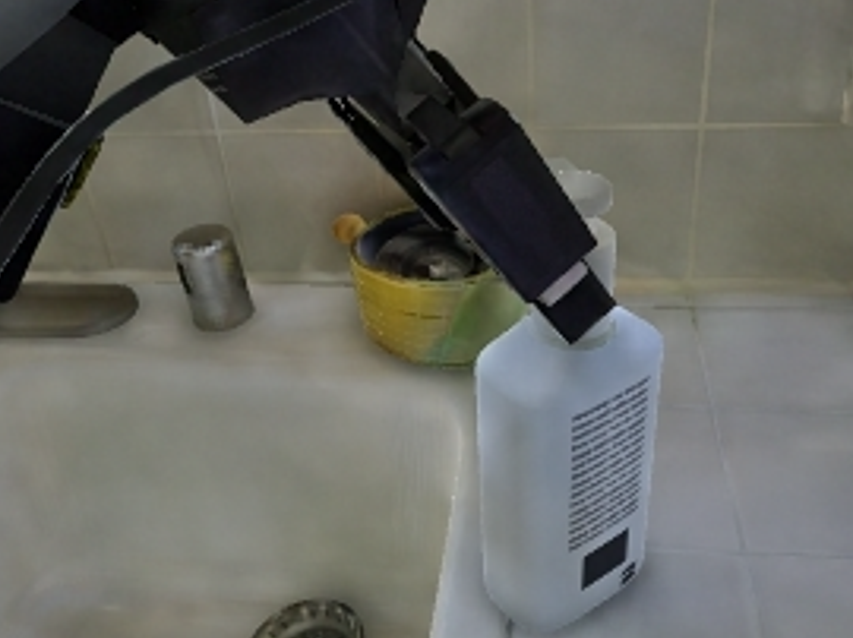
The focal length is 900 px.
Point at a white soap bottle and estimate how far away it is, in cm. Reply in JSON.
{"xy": [563, 494], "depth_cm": 35.5}
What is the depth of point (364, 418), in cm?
59.1
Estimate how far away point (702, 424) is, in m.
0.512
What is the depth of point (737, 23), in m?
0.543
